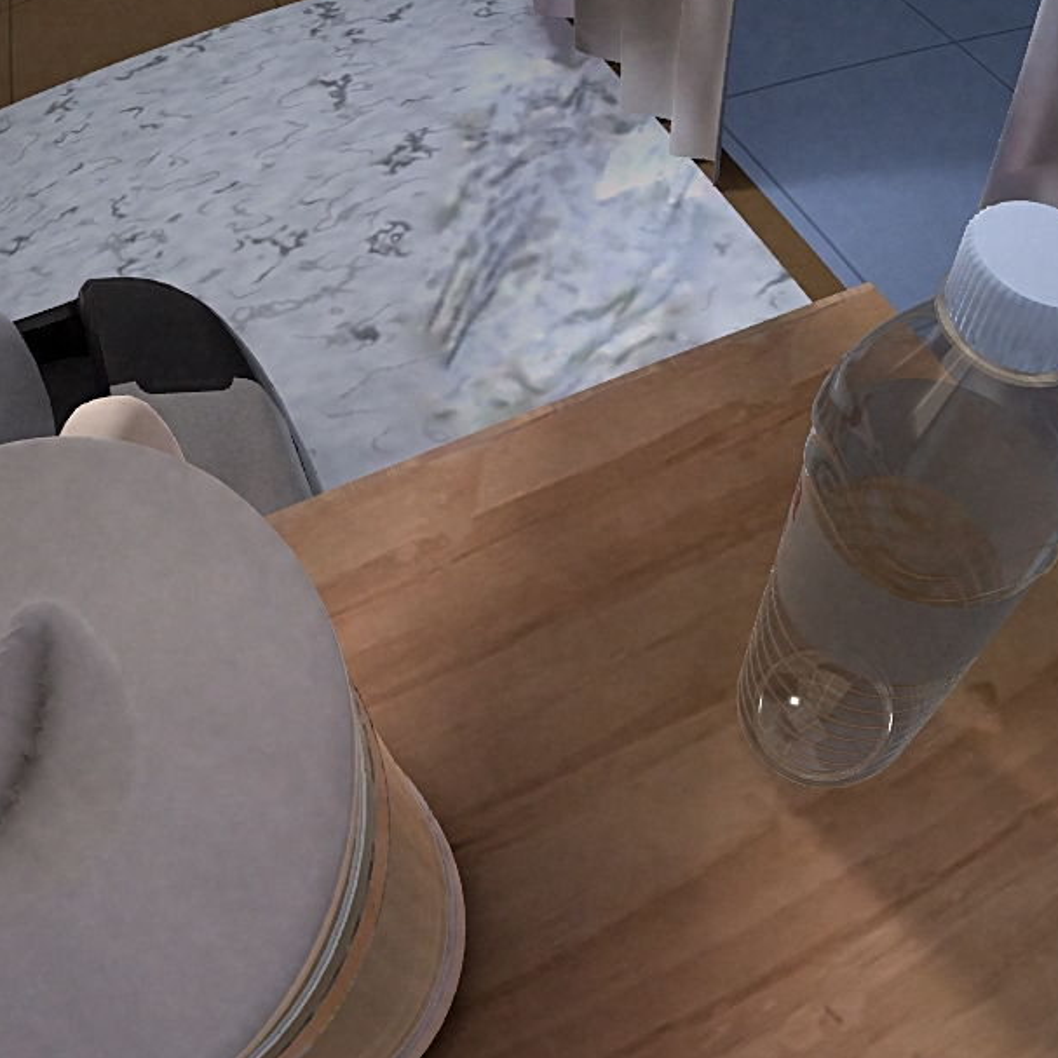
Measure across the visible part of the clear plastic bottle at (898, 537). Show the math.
Actual size ≈ 5.9 cm
Endpoints: (796, 489), (1023, 596)
Size in the image = sqrt((1023 - 796)^2 + (596 - 489)^2) = 251 px
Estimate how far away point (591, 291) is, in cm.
146.9
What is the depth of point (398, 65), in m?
1.791
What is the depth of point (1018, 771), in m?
0.352
